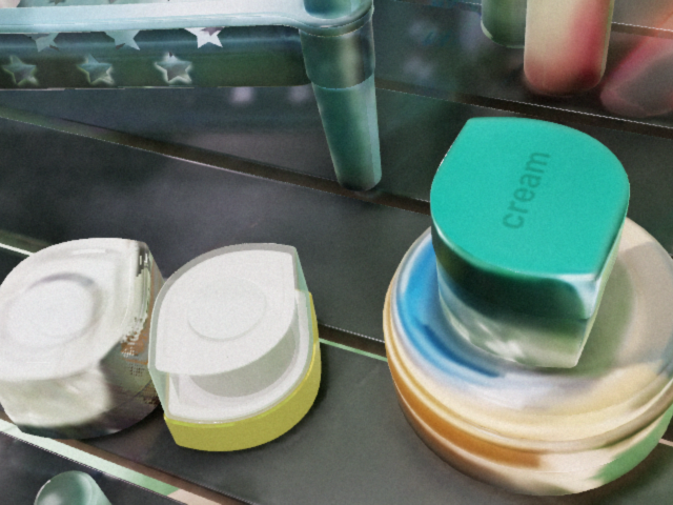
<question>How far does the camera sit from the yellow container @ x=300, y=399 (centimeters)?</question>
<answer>25</answer>
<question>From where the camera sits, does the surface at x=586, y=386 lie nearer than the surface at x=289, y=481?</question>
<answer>yes</answer>
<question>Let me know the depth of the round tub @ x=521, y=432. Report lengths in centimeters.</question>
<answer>21</answer>
